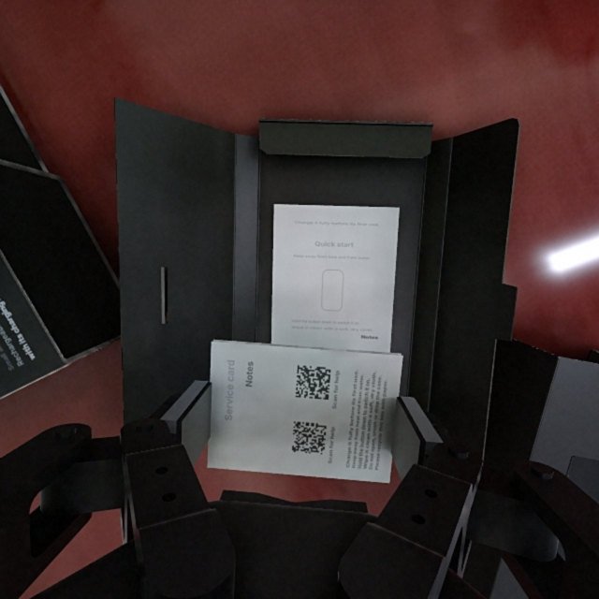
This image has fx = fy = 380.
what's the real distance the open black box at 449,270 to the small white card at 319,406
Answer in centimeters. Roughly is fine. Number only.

11

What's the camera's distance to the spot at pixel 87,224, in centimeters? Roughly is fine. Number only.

23

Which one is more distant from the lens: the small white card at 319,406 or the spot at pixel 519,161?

spot at pixel 519,161

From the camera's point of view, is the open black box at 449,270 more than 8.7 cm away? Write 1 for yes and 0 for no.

1

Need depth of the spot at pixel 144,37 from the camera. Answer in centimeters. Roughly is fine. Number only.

21

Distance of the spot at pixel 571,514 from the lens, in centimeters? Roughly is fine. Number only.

8

